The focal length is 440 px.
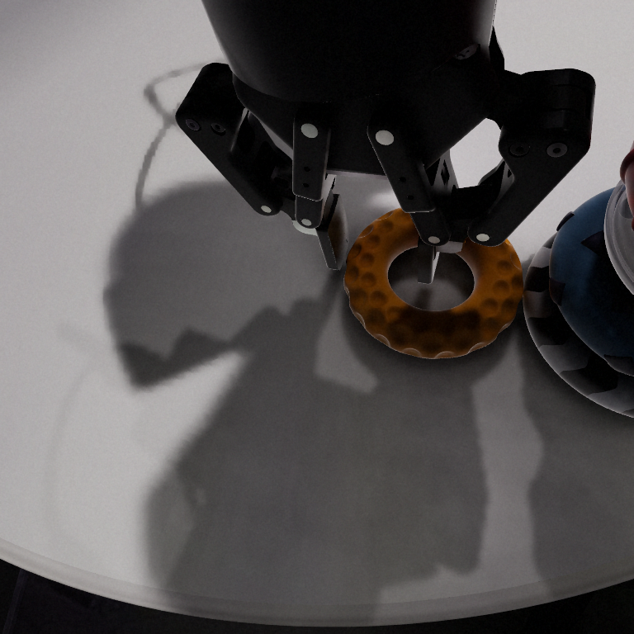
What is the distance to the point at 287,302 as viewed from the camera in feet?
0.792

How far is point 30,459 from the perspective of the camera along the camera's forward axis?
21.8cm

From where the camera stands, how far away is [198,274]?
25.6cm

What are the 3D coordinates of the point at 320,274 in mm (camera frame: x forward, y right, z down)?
(247, 2, -24)

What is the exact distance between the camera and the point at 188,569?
0.190m

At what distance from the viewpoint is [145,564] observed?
192 mm

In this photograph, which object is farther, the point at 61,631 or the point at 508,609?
the point at 61,631

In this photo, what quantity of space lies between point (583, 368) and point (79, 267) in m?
0.272

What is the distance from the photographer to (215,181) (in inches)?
11.26

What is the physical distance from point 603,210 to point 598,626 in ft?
3.986

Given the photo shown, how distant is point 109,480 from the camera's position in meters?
0.210

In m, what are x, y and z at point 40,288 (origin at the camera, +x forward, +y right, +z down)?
(0.263, -0.164, -0.017)

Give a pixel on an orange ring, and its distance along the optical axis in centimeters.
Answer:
(398, 228), 22.8 centimeters

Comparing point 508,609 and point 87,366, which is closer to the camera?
point 508,609

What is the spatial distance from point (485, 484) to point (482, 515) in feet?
0.042

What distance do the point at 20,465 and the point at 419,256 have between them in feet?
0.712

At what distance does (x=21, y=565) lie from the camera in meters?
0.197

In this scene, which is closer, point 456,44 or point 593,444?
point 456,44
